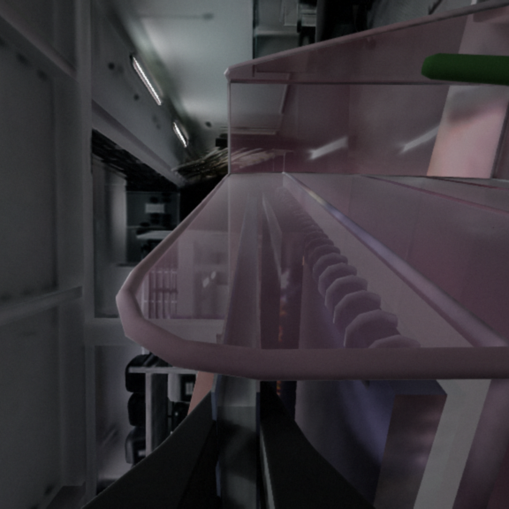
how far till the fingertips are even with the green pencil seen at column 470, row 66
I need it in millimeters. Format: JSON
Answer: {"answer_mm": 70}
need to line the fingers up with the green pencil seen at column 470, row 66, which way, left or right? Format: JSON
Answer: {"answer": "right"}
